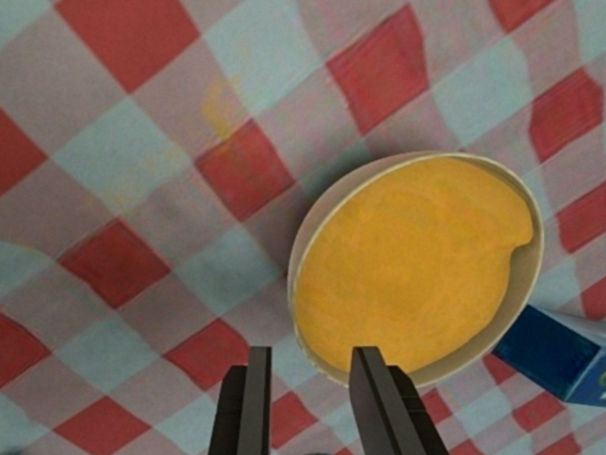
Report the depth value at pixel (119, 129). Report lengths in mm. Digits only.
145

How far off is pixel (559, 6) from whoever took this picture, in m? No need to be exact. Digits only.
0.18

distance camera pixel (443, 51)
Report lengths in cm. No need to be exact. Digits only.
17

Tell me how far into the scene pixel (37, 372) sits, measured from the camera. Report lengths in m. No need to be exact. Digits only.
0.18

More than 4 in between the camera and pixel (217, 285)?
Yes.

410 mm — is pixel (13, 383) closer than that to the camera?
Yes.

